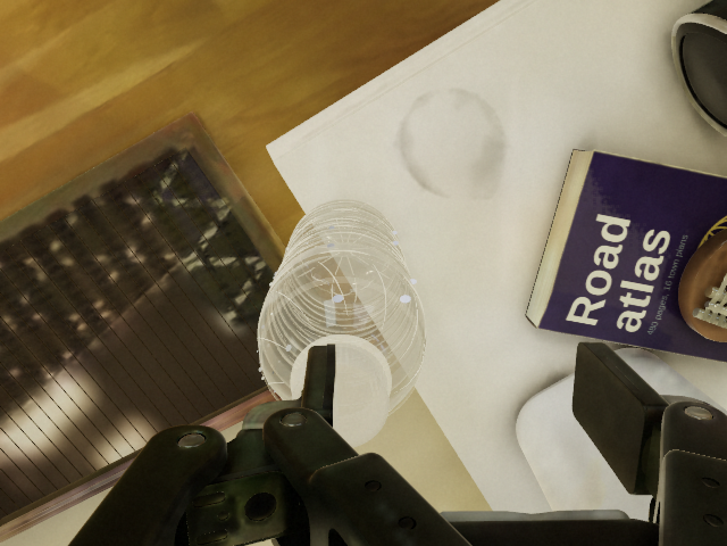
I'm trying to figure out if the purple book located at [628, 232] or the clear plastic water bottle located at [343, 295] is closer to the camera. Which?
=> That would be the clear plastic water bottle.
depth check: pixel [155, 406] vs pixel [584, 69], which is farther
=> Looks like pixel [155, 406].
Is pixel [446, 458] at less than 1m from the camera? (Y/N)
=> Y.
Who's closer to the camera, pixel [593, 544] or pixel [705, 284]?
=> pixel [593, 544]
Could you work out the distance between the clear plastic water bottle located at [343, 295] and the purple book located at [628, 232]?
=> My estimate is 0.207m.
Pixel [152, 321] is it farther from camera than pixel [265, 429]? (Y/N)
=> Y.
